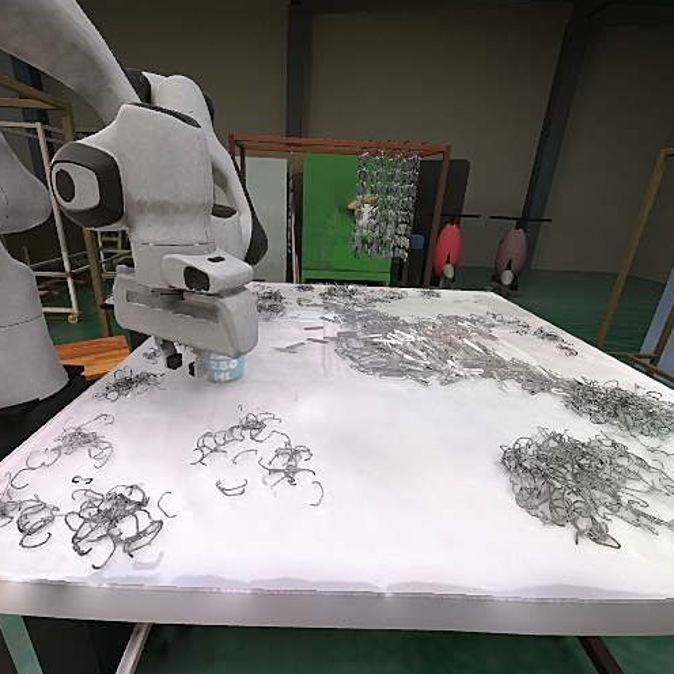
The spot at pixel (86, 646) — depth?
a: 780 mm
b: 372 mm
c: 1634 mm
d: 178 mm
a
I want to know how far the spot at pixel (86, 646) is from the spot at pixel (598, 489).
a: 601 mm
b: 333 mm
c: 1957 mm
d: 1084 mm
d
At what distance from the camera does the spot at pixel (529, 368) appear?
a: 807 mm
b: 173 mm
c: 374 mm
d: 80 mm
a
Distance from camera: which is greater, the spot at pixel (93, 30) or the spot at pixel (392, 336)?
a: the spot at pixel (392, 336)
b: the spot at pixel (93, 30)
a
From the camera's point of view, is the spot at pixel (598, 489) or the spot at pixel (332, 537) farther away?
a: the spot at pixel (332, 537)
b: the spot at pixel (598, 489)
b
